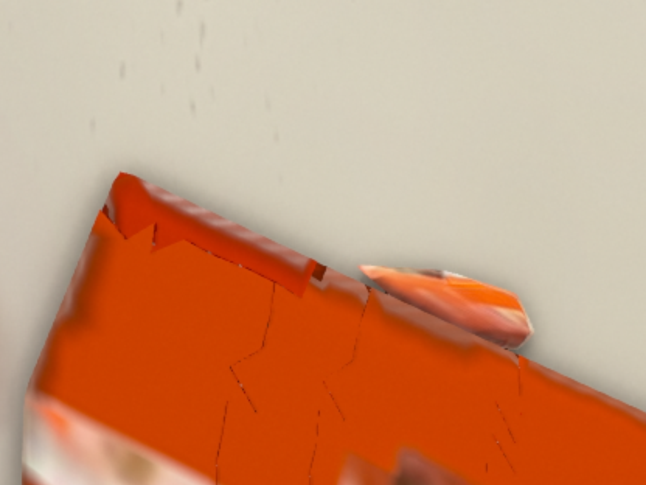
**Tell me the distance between the orange packet at (281, 434) and the spot at pixel (210, 260).**
7.5 cm

**I'm wondering how far the spot at pixel (48, 279) is from the spot at pixel (402, 390).**
14.9 cm

**How far away does the orange packet at (281, 434) sit from the point where this was shot?**
40.0 cm

**What's the distance to the spot at pixel (48, 279) from the camera position?**
41.7 cm

**Let me know whether the spot at pixel (210, 260) is farther from the camera than 20 cm.**
yes

